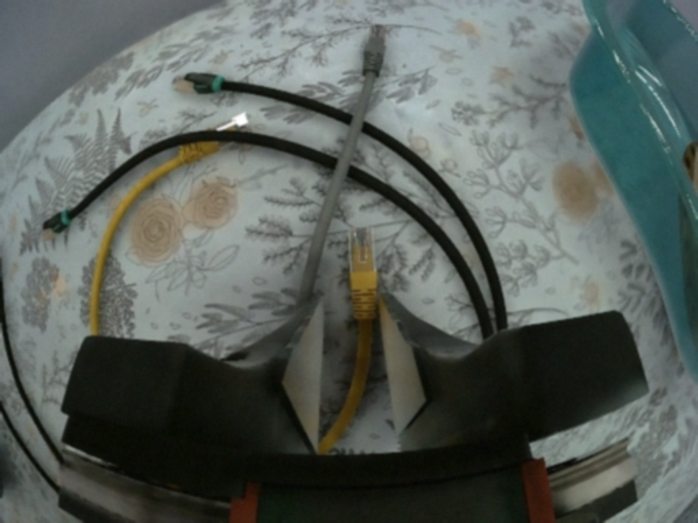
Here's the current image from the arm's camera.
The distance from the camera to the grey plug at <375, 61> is 15.3 cm.
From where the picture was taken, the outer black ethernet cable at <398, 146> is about 15.1 cm away.
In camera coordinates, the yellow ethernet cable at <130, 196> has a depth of 14.7 cm.
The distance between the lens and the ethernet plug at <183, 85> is 15.5 cm.
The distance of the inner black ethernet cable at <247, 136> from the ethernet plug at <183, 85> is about 7.5 cm.
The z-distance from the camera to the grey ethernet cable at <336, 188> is 13.8 cm.
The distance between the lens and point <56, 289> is 15.3 cm.
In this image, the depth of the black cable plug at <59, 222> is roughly 14.6 cm.
